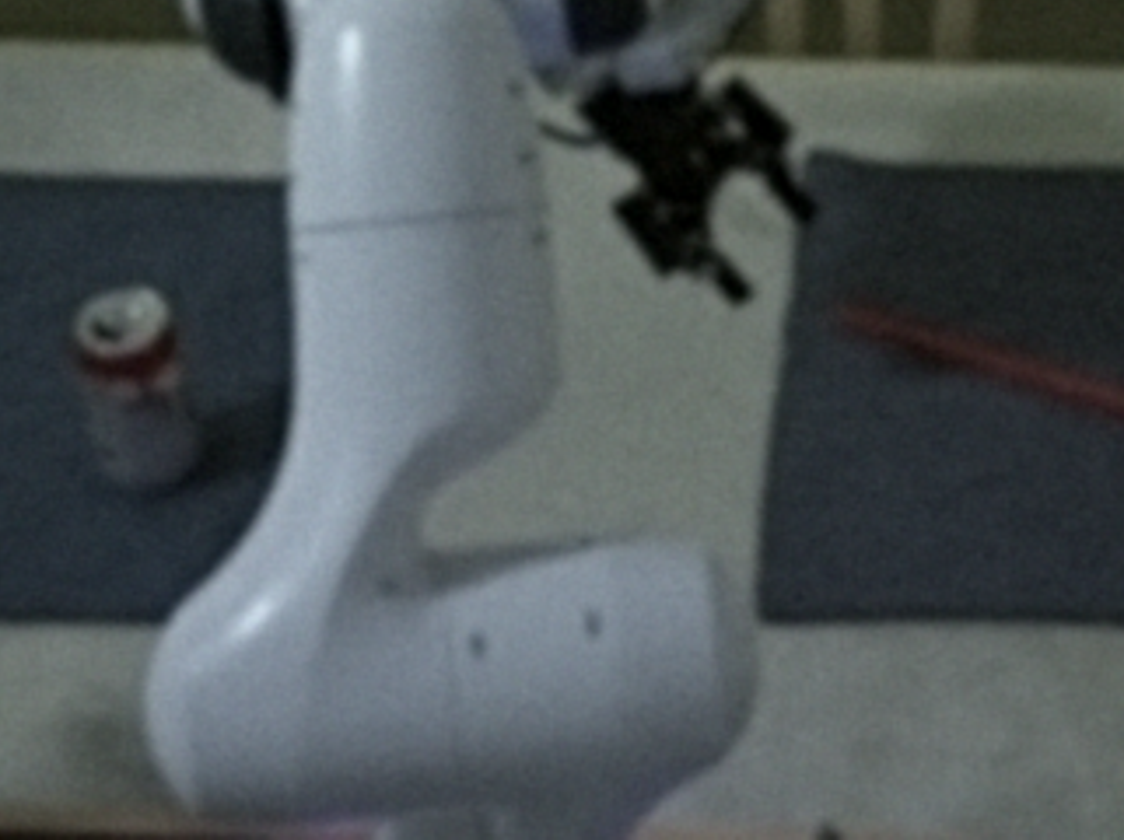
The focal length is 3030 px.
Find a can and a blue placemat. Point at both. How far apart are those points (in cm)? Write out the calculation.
Can: pixel (148, 425), depth ≈ 185.5 cm
Blue placemat: pixel (877, 418), depth ≈ 194.7 cm
Gap in the image plane ≈ 44.6 cm
Depth gap = 194.7 - 185.5 = 9.2 cm
Total distance = √(gap in the image plane² + depth gap²) = √(44.6² + 9.2²) = 45.5 cm
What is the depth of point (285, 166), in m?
2.172
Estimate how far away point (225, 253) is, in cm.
208.6
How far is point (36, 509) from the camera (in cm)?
188.2
